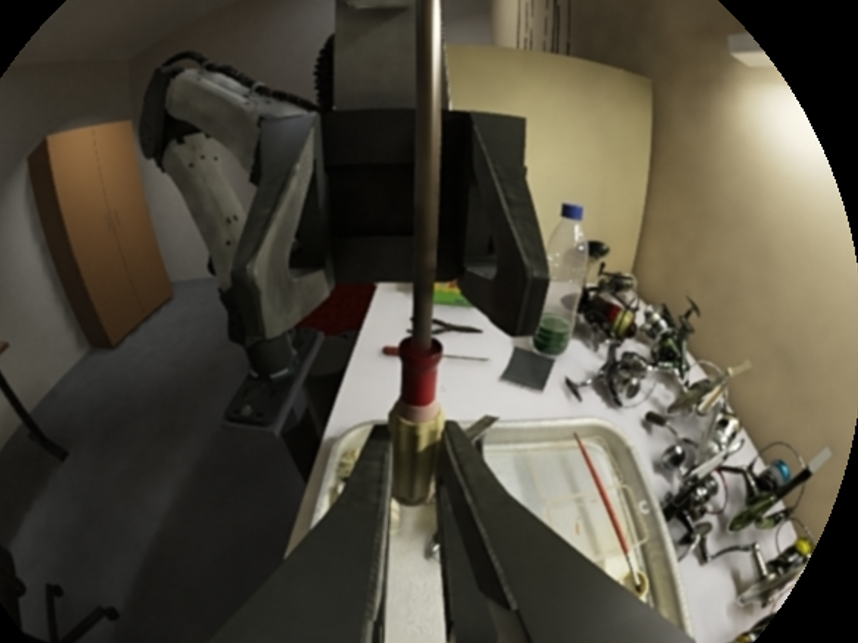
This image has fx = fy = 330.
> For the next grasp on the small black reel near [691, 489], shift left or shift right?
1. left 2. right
2. right
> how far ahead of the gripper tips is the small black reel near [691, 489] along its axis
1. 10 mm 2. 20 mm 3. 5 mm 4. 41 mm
2. 20 mm
